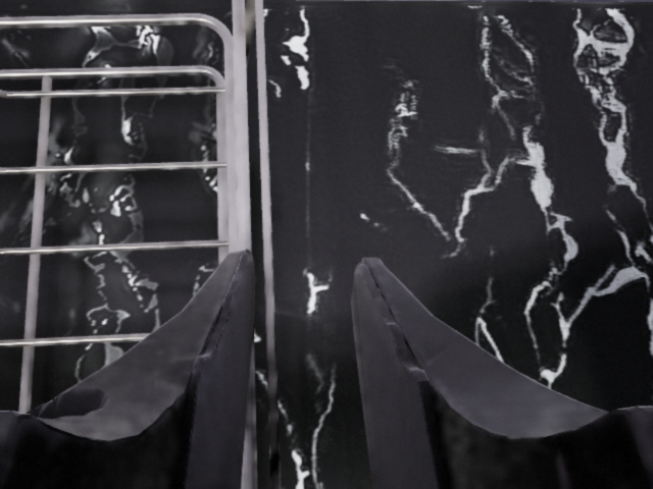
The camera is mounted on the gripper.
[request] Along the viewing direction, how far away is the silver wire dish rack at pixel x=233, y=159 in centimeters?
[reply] 21.4 cm
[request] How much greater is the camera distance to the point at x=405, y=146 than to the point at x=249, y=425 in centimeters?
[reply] 11.5 cm
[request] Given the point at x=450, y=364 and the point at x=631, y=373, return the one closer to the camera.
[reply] The point at x=450, y=364
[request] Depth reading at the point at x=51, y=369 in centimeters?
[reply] 24.4 cm
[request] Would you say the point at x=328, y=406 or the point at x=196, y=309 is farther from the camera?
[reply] The point at x=328, y=406
